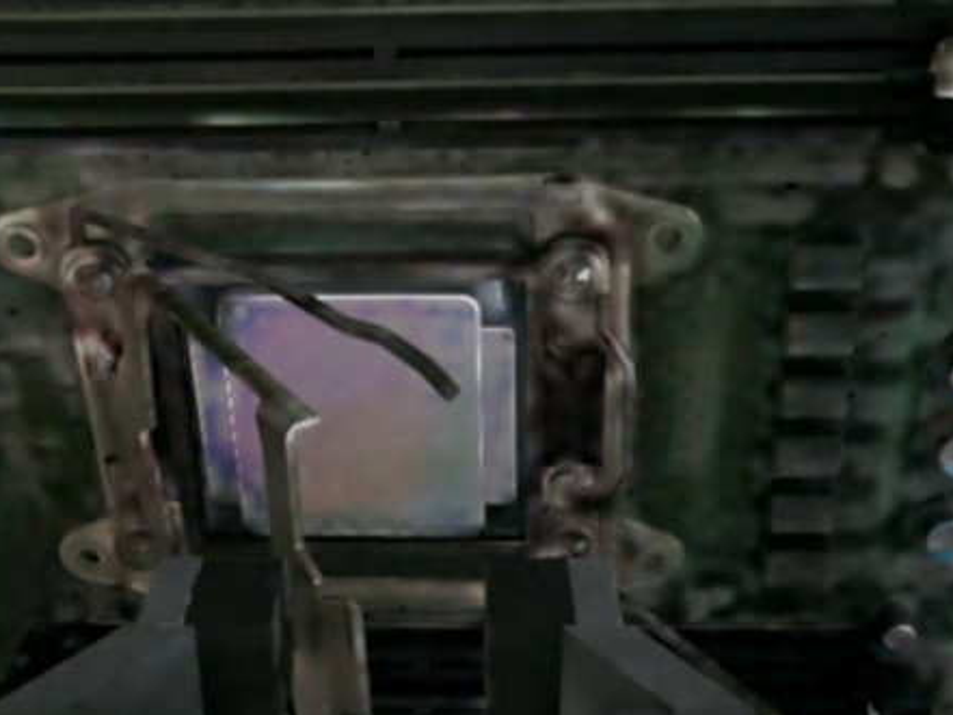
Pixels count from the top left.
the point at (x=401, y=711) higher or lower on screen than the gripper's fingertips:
lower
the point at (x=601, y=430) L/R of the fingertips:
right
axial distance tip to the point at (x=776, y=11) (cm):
5.1
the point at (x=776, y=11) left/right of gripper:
right
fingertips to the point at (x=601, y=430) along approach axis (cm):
5.7
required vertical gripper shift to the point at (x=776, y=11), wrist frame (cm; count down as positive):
-5.9
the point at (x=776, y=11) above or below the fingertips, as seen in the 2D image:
above
